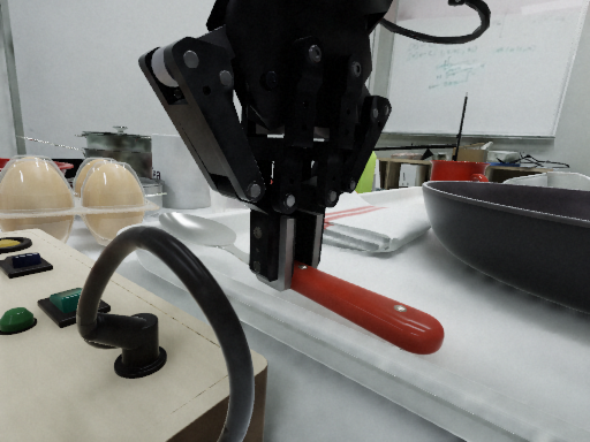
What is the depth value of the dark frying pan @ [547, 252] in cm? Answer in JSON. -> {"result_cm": 17.2}
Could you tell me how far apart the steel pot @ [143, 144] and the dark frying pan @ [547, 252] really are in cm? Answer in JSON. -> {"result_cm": 48.4}
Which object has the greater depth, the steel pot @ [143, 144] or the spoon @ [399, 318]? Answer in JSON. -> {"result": "steel pot"}
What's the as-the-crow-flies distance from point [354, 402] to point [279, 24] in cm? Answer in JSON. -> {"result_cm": 13.8}
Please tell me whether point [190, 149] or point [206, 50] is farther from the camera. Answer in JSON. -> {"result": "point [190, 149]"}
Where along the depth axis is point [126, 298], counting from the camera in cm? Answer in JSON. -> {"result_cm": 12.0}
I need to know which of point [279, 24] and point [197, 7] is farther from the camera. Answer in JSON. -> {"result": "point [197, 7]"}
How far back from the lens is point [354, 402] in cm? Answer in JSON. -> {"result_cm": 11.5}
